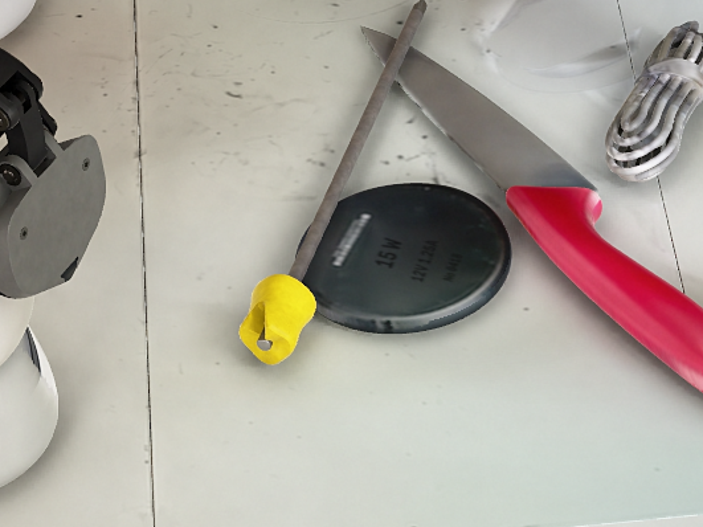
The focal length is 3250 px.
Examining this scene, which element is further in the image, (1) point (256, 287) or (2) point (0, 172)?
(1) point (256, 287)

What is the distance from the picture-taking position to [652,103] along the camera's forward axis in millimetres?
1335

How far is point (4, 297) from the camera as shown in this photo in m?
1.159

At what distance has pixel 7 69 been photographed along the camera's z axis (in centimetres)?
108.6

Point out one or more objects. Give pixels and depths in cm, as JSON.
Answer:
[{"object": "red handled kitchen knife", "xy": [697, 334], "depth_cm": 123.1}, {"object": "yellow handled screwdriver", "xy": [269, 323], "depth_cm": 123.7}, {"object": "bundled grey cord", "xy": [673, 85], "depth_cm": 133.8}]

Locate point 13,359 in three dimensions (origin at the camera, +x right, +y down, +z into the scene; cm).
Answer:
(-12.3, 3.5, 118.9)

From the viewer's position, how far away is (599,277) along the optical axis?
1259mm

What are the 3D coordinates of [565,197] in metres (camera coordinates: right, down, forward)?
(0.085, -0.026, 1.296)

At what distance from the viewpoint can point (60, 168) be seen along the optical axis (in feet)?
3.637

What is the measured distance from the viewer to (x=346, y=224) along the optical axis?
1.305 meters

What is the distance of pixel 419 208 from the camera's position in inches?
51.56

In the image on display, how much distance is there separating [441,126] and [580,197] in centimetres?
8.3

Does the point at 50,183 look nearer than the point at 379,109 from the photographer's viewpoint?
Yes

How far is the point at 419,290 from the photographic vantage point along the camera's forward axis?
1.272 metres

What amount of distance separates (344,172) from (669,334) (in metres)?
0.164

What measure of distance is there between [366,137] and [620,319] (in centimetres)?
15.2

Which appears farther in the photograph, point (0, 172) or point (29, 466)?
point (29, 466)

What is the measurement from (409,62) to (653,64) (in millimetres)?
107
